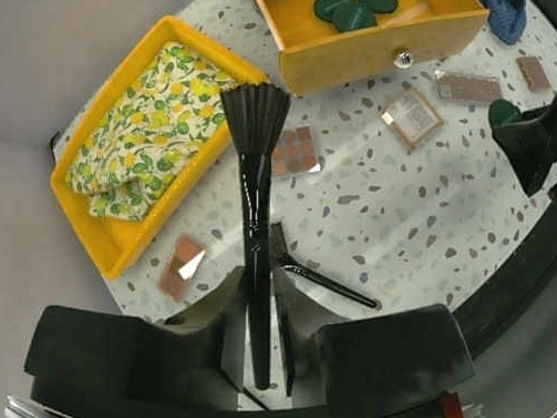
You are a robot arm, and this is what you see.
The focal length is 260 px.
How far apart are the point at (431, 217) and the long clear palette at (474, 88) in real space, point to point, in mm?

215 millimetres

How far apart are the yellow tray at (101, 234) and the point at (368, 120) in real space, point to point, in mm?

464 millimetres

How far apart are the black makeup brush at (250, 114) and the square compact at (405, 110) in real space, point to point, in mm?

282 millimetres

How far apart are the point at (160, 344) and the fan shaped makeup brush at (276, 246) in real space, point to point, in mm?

314 millimetres

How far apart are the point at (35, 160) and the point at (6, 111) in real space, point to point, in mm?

143 millimetres

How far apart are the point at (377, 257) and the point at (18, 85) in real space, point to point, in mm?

680 millimetres

